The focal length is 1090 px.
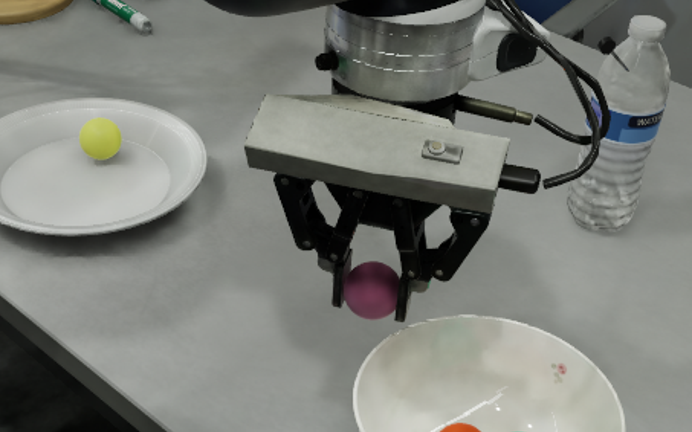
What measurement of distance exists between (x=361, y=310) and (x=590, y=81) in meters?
0.221

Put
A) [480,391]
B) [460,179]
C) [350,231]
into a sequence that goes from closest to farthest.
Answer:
[460,179] < [350,231] < [480,391]

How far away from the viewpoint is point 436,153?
1.810ft

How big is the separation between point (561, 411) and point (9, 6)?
842 mm

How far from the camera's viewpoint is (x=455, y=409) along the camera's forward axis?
78.3 centimetres

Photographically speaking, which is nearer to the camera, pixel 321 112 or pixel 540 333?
pixel 321 112

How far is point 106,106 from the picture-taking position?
1084 mm

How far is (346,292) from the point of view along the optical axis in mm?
724

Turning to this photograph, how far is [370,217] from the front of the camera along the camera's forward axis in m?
0.685

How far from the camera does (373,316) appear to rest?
2.365ft

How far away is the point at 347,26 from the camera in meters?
0.587

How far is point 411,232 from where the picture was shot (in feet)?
2.215

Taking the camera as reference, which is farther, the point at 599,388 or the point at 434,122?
the point at 599,388

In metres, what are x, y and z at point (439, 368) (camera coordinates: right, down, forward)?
(0.067, 0.111, 0.785)

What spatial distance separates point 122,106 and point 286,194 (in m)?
0.447

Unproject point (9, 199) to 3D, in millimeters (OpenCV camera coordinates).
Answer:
(-306, -15, 987)

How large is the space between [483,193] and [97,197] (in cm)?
54.0
